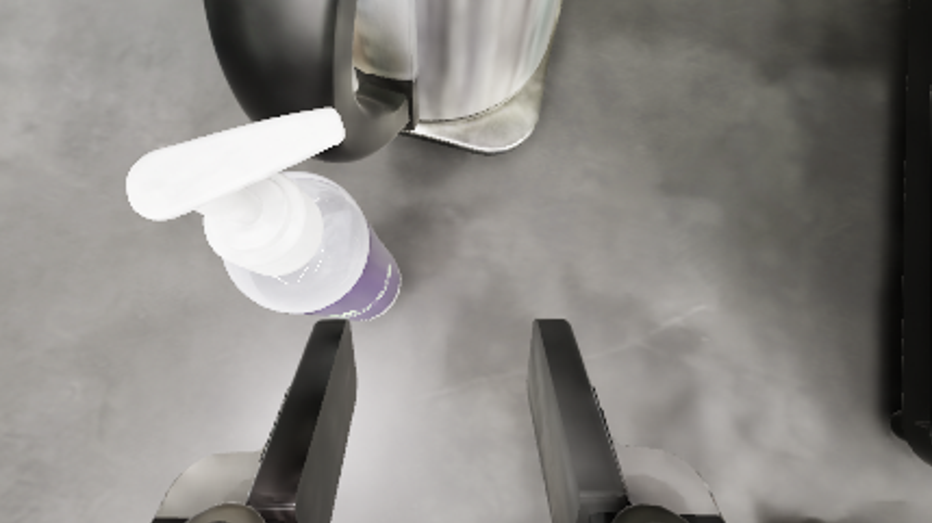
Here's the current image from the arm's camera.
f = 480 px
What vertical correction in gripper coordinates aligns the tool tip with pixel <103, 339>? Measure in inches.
The gripper's vertical error to pixel <103, 339>, expressed in its own frame, is 5.1 inches down.
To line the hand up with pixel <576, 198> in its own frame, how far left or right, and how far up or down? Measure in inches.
In the gripper frame, pointing the fingers straight at pixel <576, 198> calls for a shift of 3.3 inches right and 2.6 inches down.
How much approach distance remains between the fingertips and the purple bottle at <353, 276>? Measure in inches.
2.1 inches more.
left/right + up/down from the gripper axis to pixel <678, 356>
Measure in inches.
To line the gripper up with pixel <678, 356> in its own frame, it should move 5.5 inches right and 5.5 inches down.
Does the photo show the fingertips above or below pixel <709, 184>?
In the photo, the fingertips are below pixel <709, 184>.
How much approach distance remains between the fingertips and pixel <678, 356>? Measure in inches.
5.4 inches more.
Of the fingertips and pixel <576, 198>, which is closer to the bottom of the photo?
The fingertips are closer to the bottom edge than pixel <576, 198>.
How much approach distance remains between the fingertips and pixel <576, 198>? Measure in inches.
7.9 inches more.
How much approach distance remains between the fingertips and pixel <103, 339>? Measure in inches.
5.6 inches more.
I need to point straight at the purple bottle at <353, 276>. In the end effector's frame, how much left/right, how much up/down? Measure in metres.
To center the purple bottle at <353, 276> on the tool axis, the gripper moves 0.030 metres left and 0.020 metres down.
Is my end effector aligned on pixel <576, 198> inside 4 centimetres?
no
